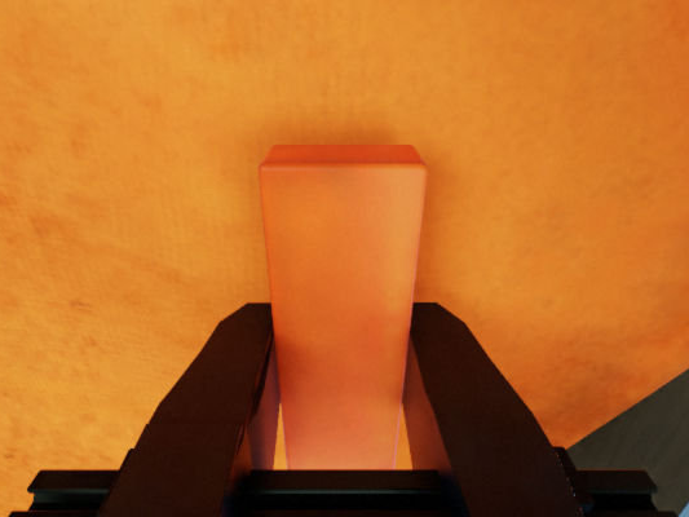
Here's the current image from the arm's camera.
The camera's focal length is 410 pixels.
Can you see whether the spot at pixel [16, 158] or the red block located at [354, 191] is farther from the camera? The spot at pixel [16, 158]
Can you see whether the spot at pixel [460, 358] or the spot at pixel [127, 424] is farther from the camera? The spot at pixel [127, 424]
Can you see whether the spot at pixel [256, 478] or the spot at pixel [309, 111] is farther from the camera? The spot at pixel [309, 111]
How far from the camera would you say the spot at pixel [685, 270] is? 4.1in
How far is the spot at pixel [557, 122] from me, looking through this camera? 3.4in
